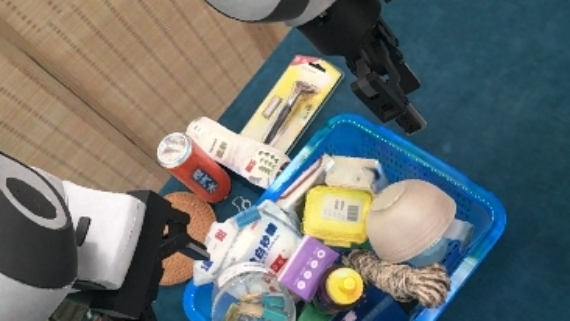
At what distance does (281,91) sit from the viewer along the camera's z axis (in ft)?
3.004

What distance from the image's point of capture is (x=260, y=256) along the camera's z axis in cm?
70.4

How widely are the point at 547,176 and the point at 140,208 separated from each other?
557 millimetres

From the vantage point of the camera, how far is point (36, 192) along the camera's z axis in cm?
30.2

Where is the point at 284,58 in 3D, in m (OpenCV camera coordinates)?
(-0.002, -0.178, 0.952)

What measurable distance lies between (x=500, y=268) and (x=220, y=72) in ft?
3.680

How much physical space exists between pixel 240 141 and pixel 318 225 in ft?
0.690

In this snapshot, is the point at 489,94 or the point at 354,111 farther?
the point at 354,111

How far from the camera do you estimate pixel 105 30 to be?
51.75 inches

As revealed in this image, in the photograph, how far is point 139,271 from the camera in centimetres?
38.2

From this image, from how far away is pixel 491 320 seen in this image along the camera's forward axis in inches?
25.94

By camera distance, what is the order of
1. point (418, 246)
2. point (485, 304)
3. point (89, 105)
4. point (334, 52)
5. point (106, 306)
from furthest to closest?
point (89, 105)
point (485, 304)
point (418, 246)
point (334, 52)
point (106, 306)

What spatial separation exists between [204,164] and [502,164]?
41.4cm

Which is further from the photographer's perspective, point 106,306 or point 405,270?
point 405,270

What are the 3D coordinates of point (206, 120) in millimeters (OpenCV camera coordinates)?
(-128, -64, 879)

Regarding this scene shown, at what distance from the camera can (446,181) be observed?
0.651m

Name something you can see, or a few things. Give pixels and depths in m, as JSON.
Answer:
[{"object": "purple box", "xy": [299, 268], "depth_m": 0.634}, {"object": "red can", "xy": [182, 147], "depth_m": 0.759}, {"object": "clear container", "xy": [232, 271], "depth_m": 0.666}, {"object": "yellow razor package", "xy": [279, 133], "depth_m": 0.860}, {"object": "beige bowl", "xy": [394, 228], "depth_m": 0.615}]

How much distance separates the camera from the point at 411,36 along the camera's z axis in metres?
0.882
